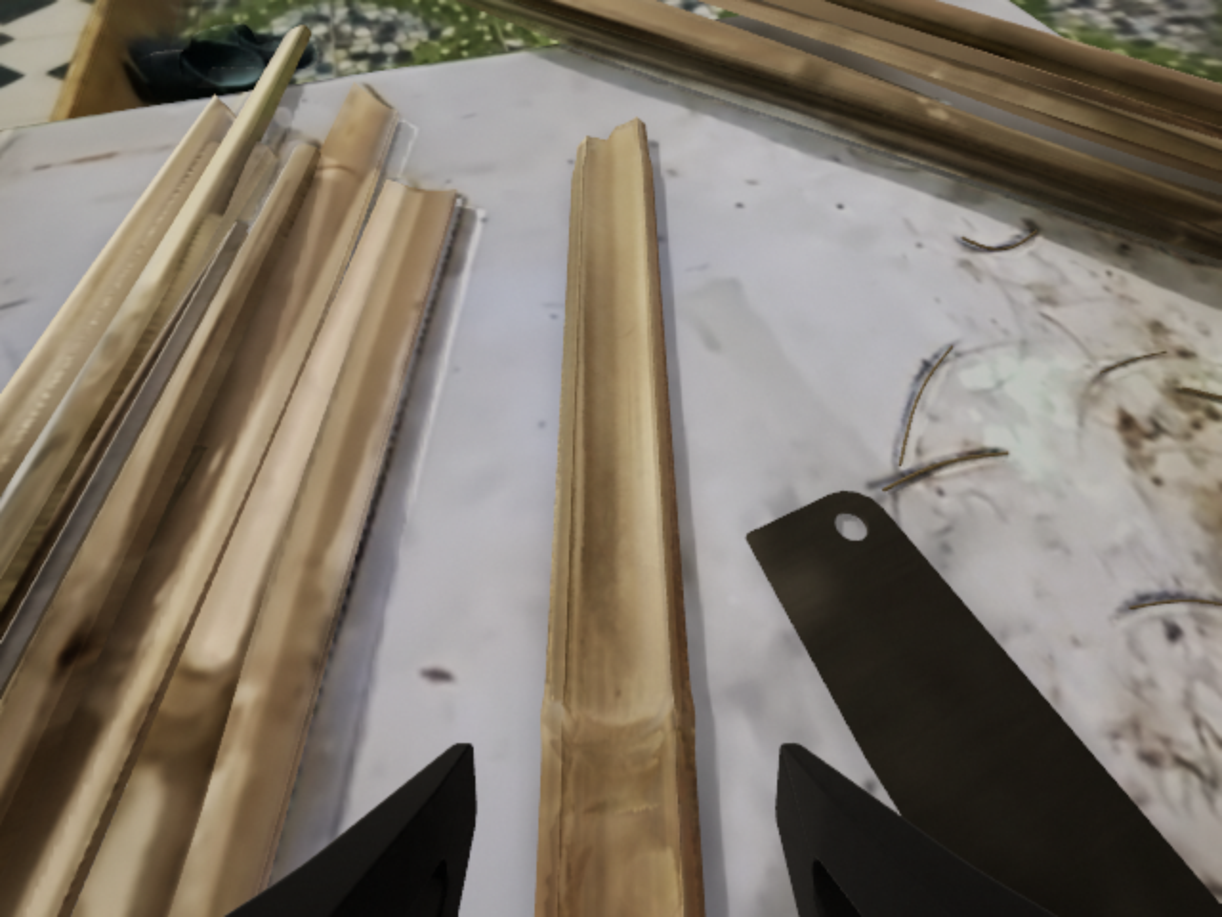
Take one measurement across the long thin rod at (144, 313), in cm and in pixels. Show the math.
Actual size: about 1.8 cm
Opposite edges: (124, 301), (163, 324)
Apparent size = sqrt((163 - 124)^2 + (324 - 301)^2) = 45 px
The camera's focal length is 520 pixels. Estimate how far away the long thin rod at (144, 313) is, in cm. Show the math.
Depth = focal length * actual size / apparent size = 520 * 1.8 / 45 = 20.8 cm
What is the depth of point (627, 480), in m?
0.174
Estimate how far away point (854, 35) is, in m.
0.256
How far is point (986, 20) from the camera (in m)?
0.244
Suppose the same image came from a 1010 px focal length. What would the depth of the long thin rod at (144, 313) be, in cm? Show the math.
Depth = focal length * actual size / apparent size = 1010 * 1.8 / 45 = 40.4 cm
